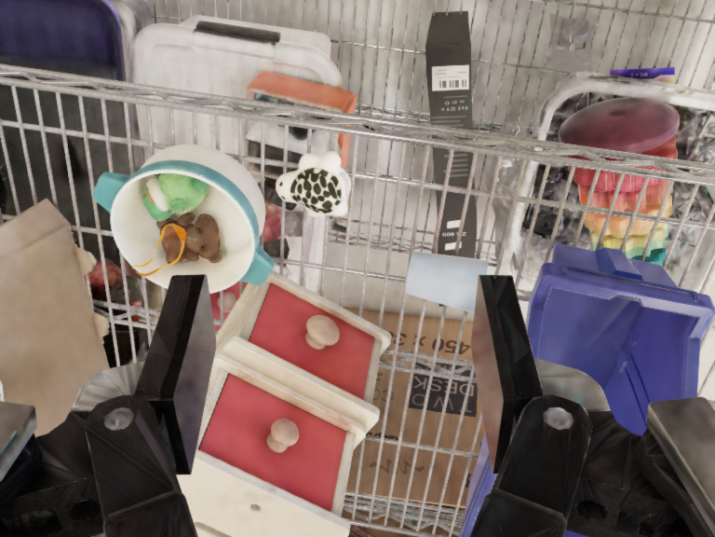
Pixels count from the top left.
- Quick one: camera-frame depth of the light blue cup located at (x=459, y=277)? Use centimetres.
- 65.3 centimetres.
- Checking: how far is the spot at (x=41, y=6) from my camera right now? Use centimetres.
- 100.8 centimetres.
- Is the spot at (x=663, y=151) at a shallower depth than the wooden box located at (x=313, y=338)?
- Nope.
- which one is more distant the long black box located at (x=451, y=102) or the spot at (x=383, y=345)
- The long black box located at (x=451, y=102).
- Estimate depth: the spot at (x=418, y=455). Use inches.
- 53.3 inches.
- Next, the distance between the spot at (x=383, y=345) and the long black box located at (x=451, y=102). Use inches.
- 19.1 inches.
